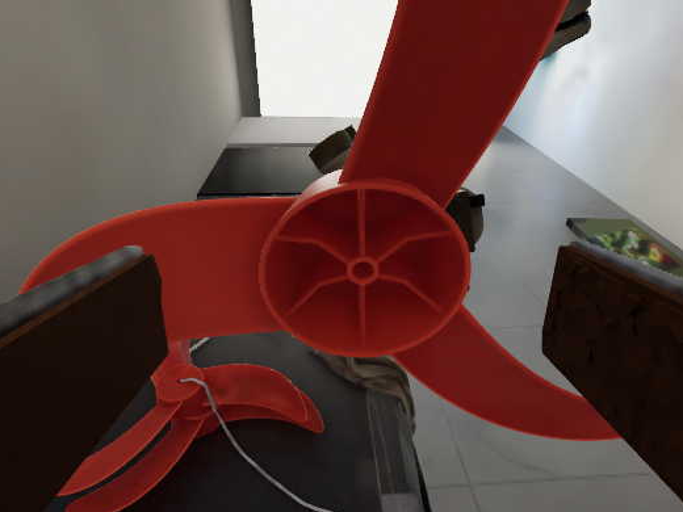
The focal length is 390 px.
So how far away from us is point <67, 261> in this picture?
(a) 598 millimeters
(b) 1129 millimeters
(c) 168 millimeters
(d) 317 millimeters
c
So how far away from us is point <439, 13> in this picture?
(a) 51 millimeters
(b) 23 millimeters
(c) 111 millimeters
c
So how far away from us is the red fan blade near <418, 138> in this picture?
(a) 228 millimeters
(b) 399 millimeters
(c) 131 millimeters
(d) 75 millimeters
c
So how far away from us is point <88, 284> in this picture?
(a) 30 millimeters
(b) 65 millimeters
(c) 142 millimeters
b
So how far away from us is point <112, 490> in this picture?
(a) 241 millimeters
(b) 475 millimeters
b
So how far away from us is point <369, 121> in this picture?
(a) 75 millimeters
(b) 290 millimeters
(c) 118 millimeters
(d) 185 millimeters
c
